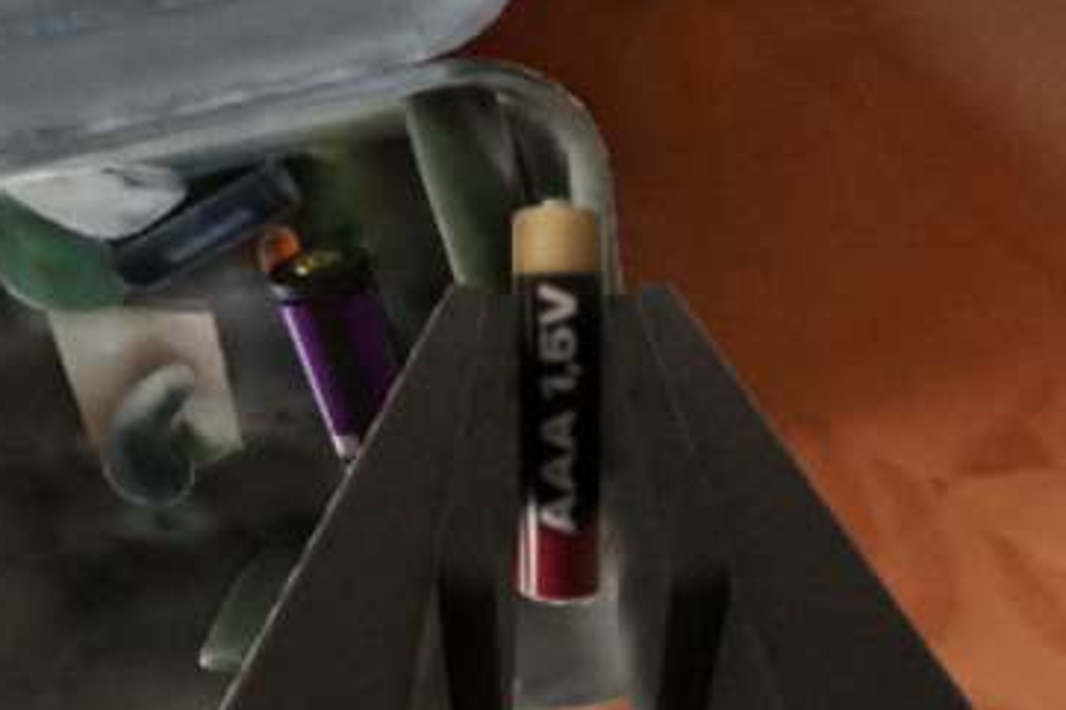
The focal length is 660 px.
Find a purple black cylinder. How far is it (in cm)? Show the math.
Pixel: (343, 290)
Edges: (303, 369), (391, 333)
Span in the image = √((391 - 303)² + (369 - 333)²) = 95 px
Physical span ≈ 2.1 cm
Depth = focal length × physical span / span in the image = 660 × 2.1 / 95 = 14.6 cm
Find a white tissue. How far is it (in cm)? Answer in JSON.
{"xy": [72, 201], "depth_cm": 13.0}
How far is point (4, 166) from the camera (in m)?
0.09
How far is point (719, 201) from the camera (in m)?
0.16
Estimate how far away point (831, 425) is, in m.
0.20
